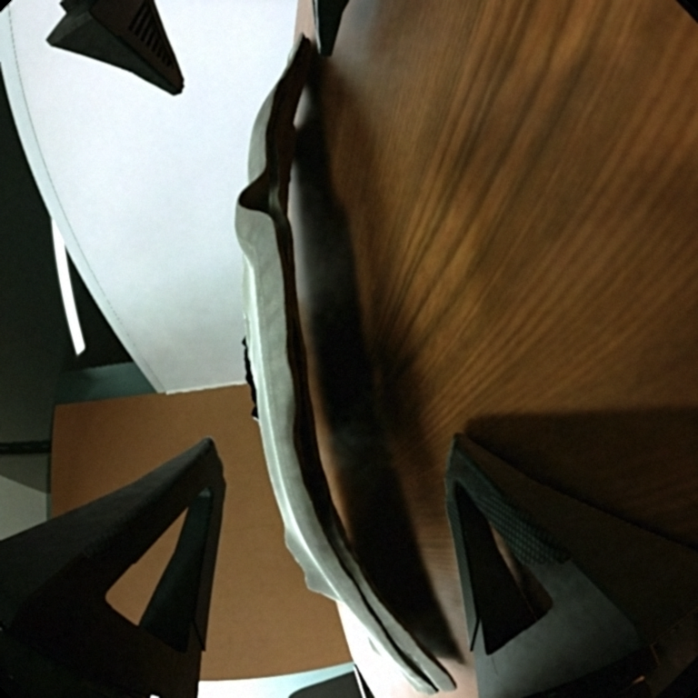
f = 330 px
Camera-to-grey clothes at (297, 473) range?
4.9 inches from the camera.

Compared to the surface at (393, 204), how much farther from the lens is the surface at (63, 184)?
Something like 7.9 inches.

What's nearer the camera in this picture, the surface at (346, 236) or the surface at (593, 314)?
The surface at (593, 314) is in front.

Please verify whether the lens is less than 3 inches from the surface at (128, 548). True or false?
True.

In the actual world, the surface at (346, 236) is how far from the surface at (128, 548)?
Roughly 7.0 inches in a straight line.

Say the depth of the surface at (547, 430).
It's about 2.4 inches away.

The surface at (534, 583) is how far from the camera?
2.5 inches from the camera.

